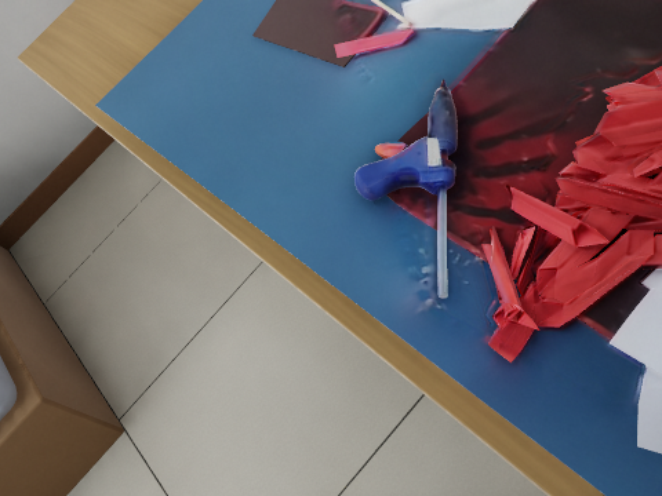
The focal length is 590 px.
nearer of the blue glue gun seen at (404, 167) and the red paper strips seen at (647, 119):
red paper strips
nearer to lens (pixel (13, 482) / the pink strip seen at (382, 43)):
pink strip seen at (382, 43)
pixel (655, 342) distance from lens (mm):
411
